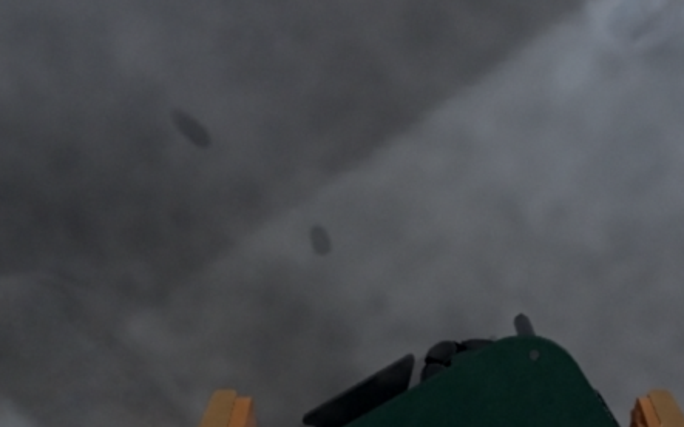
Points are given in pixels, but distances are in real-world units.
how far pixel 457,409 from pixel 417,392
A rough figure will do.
My estimate is 5 centimeters.
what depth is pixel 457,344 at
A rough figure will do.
It's 100 centimeters away.
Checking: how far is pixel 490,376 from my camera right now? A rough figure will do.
79 centimeters.
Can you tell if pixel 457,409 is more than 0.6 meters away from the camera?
Yes
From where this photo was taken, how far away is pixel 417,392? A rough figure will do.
Looks like 80 centimeters.
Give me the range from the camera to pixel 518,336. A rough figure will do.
Close to 78 centimeters.
